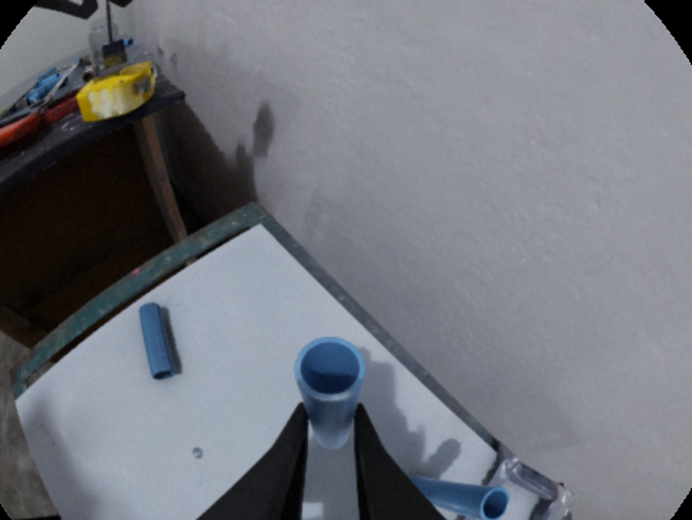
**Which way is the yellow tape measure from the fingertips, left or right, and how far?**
0.220 meters left.

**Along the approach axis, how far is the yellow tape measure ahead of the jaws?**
0.135 meters.

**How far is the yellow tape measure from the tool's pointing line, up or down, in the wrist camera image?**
0.186 meters up.

